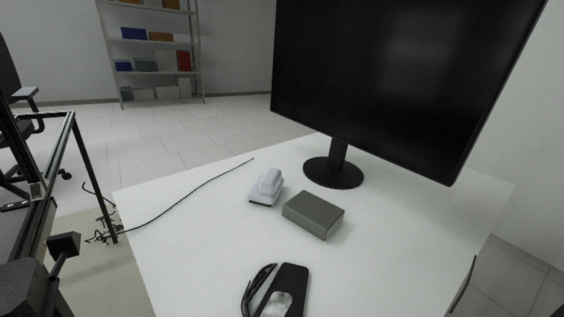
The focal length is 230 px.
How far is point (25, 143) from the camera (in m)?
0.460
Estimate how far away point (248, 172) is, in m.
0.712
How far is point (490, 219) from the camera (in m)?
0.600
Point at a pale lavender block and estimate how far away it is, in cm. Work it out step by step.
Pixel: (266, 190)
Edge pixels: (257, 204), (275, 168)
Size in pixels = sqrt((275 - 257)^2 + (204 - 168)^2) = 40 px
True size ≈ 10.4 cm
Depth = focal length * true size / size in pixels = 230 * 10.4 / 40 = 59.8 cm
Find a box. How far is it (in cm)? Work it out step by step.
Pixel: (295, 210)
Edge pixels: (290, 198), (336, 227)
Size in pixels = sqrt((336 - 290)^2 + (227 - 198)^2) = 54 px
True size ≈ 12.4 cm
Depth = focal length * true size / size in pixels = 230 * 12.4 / 54 = 52.8 cm
